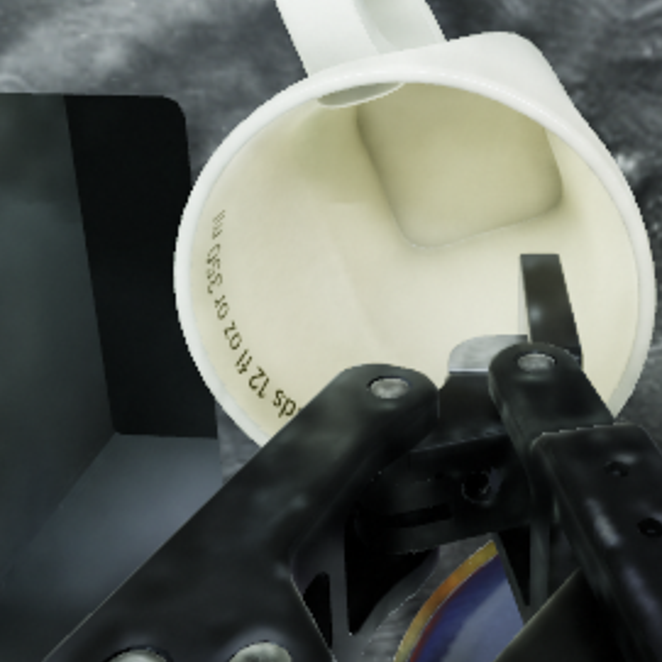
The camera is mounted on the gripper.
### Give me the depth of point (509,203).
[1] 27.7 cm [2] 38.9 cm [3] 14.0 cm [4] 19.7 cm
1

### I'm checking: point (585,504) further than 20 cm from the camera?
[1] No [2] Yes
1

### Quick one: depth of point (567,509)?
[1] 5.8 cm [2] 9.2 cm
2

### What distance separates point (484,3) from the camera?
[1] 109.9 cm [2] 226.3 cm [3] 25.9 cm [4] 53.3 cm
3

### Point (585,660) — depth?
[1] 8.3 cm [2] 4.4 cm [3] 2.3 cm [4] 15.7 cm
1

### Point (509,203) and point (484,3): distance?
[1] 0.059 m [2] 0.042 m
1

